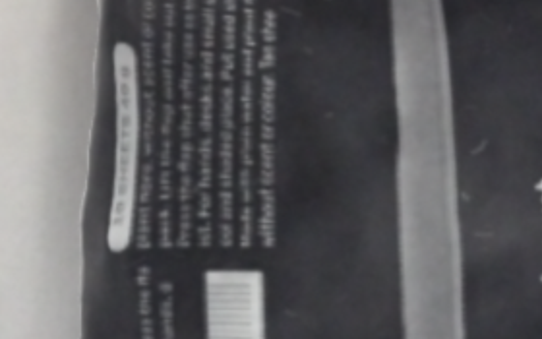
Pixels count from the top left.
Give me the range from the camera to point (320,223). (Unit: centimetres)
7.9
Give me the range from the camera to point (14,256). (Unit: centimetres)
11.4
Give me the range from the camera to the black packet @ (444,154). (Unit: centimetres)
8.0
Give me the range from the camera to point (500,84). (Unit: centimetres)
8.2
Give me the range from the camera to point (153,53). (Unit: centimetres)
8.0
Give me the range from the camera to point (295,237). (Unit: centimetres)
7.9
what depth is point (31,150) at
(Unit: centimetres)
11.3
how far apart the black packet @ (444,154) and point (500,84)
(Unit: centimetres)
1.2
